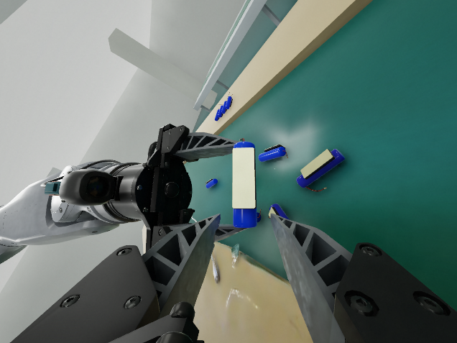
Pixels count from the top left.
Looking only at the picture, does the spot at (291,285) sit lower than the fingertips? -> yes
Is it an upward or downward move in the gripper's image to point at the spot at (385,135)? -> up
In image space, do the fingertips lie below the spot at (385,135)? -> yes
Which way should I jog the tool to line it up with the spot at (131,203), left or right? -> left
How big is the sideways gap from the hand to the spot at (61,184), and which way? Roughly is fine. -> 14 centimeters to the left
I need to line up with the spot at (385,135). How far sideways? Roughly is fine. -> 15 centimeters to the right
